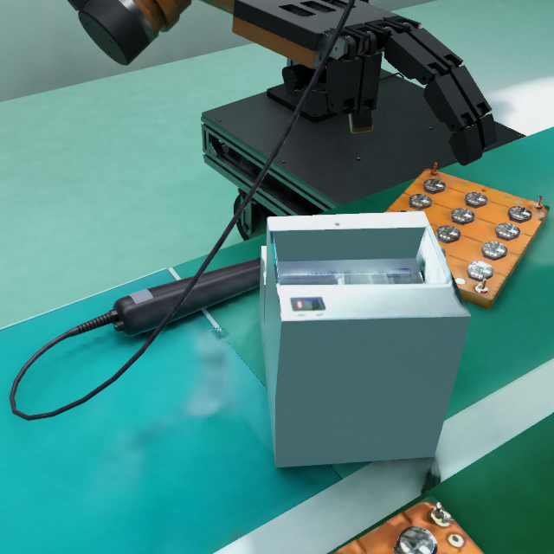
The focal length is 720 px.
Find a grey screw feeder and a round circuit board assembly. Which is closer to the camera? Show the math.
Grey screw feeder: pixel (350, 325), depth ≈ 45.4 cm
Round circuit board assembly: pixel (475, 269), depth ≈ 70.8 cm
Compare the depths: 45.4 < 70.8
Closer: grey screw feeder
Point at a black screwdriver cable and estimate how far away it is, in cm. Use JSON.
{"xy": [84, 327], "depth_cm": 62.2}
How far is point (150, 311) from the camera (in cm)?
63.3
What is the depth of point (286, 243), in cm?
53.2
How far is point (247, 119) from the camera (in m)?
1.692
